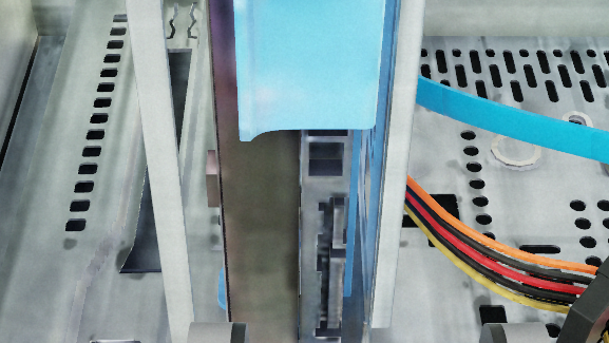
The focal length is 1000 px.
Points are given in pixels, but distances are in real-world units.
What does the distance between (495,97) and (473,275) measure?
10.5 cm

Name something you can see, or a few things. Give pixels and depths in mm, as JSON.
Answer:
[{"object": "black power connector", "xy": [604, 312], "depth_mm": 195}, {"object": "disk drive", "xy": [262, 176], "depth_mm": 166}]

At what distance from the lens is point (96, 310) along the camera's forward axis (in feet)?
0.731

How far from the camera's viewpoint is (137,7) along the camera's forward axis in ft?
0.457

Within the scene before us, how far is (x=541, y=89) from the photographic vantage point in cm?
30.9

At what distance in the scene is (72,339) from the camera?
8.51 inches

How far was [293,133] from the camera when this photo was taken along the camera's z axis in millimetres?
160

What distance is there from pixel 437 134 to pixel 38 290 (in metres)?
0.126

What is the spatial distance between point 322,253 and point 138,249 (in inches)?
2.93

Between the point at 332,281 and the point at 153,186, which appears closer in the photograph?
the point at 153,186

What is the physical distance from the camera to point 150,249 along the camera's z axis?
0.246 meters

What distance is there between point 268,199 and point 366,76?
0.033 meters

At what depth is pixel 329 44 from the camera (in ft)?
0.470

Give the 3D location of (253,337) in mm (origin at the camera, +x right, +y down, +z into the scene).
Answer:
(-10, 33, 197)

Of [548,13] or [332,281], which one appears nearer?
[332,281]

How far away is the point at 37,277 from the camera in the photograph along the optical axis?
0.227 metres

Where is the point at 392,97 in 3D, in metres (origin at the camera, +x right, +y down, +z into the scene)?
(0.014, -0.012, 0.159)
